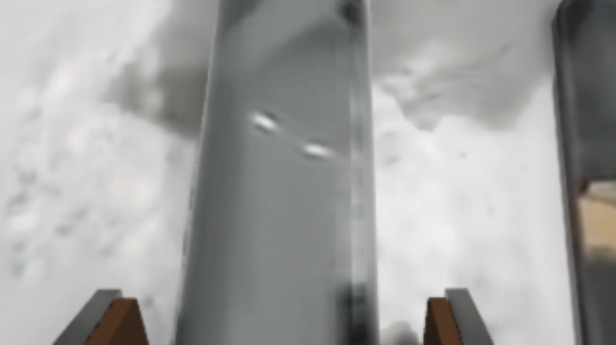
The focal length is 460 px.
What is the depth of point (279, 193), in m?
0.069
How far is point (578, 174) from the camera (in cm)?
10.3
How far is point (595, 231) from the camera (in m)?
0.098
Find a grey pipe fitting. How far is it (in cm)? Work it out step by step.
Location: (309, 193)
Edges: (194, 188), (375, 188)
Apparent span = 375 - 194 = 181 px
Real span ≈ 3.0 cm
Depth = focal length × real span / apparent span = 460 × 3.0 / 181 = 7.6 cm
